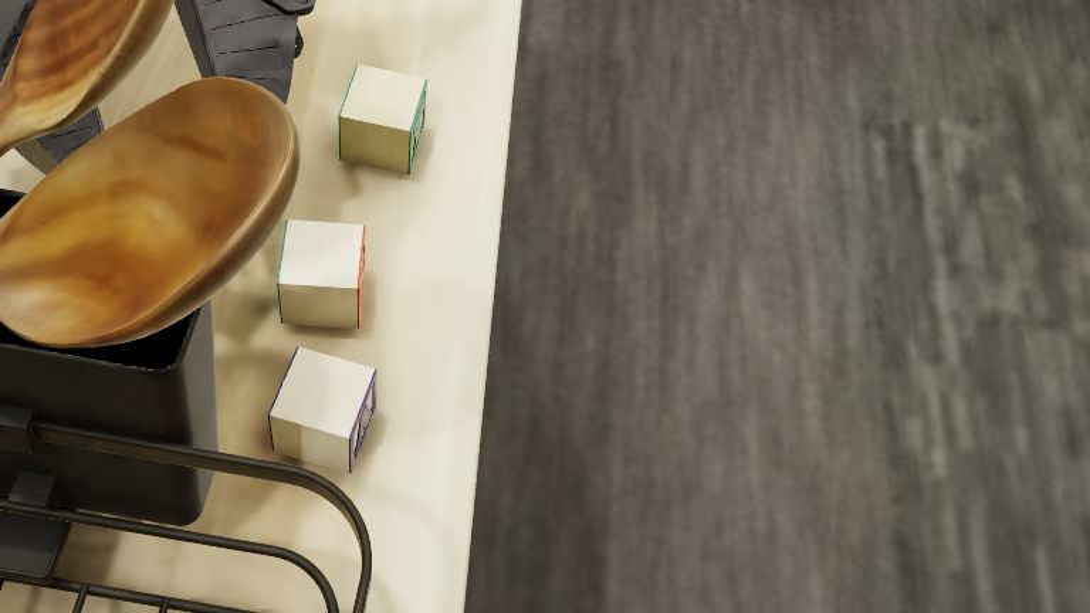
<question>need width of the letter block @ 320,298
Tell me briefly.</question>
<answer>For the letter block @ 320,298, the width is 32 millimeters.</answer>
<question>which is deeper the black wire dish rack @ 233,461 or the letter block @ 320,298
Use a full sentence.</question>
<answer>Between the black wire dish rack @ 233,461 and the letter block @ 320,298, the greater distance from the camera belongs to the letter block.</answer>
